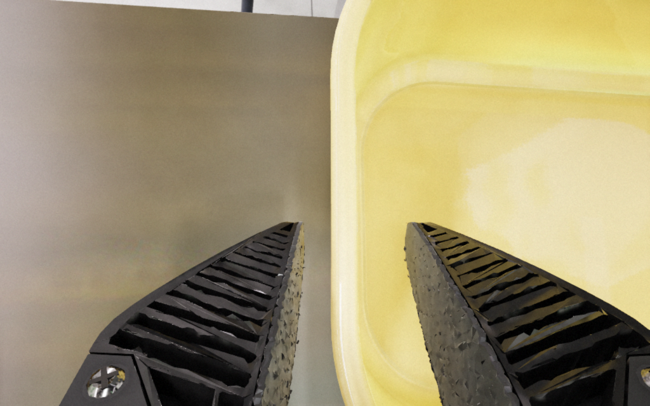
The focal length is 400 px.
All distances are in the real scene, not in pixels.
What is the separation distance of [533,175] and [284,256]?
136 mm

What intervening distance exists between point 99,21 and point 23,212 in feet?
0.264

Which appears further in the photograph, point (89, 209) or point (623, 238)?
point (623, 238)

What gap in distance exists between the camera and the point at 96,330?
144 mm

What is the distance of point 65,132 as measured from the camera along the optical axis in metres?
0.154

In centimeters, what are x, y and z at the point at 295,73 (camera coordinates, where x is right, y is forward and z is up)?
(-1.2, 17.0, 5.5)

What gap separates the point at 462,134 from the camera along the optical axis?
0.172 metres

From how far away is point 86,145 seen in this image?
15.5 centimetres

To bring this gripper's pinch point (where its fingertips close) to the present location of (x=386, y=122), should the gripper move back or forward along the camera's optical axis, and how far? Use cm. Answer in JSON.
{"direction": "forward", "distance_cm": 6.2}

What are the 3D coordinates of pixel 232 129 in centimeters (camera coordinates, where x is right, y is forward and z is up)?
(-3.7, 16.3, 2.9)

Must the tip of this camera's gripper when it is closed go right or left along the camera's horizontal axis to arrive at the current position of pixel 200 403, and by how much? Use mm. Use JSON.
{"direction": "left", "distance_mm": 25}

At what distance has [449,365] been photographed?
75mm

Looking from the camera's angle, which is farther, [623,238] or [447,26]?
[623,238]

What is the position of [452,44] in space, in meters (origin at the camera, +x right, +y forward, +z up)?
(0.051, 0.163, 0.064)

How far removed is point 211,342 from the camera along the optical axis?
0.202ft

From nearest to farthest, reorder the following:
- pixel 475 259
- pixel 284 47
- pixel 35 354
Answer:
1. pixel 475 259
2. pixel 35 354
3. pixel 284 47

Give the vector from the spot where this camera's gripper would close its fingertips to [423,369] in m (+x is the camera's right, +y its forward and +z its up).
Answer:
(0.030, 0.048, -0.056)

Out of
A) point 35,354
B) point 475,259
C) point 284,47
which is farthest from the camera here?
point 284,47

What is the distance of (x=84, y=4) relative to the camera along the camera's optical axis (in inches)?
6.44

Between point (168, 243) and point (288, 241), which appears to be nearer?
point (288, 241)

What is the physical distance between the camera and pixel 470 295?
7.0 cm

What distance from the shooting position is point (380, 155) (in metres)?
0.166

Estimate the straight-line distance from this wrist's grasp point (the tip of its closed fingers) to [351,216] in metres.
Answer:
0.012

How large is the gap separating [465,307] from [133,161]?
136 mm

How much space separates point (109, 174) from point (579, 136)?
0.197m

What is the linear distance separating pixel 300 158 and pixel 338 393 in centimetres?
9.2

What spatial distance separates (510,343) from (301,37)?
0.151 m
